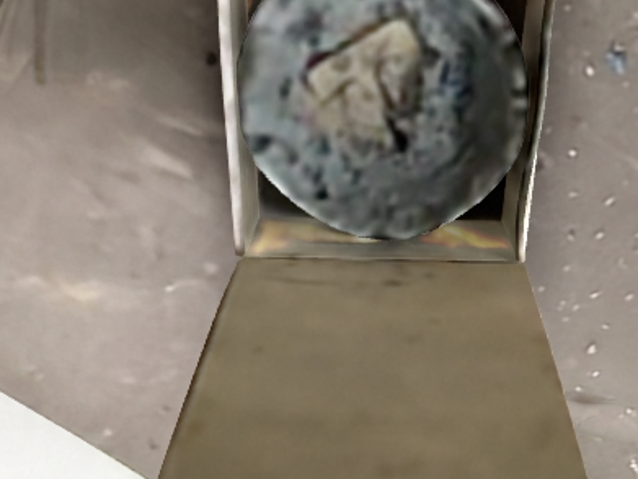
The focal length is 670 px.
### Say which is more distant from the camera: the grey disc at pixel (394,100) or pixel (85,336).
Pixel (85,336).

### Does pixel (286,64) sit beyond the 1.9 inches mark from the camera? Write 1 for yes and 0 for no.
1

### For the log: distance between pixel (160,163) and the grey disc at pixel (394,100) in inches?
1.9 inches.

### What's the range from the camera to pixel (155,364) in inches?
6.4 inches.

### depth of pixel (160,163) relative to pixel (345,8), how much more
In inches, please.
1.0 inches.

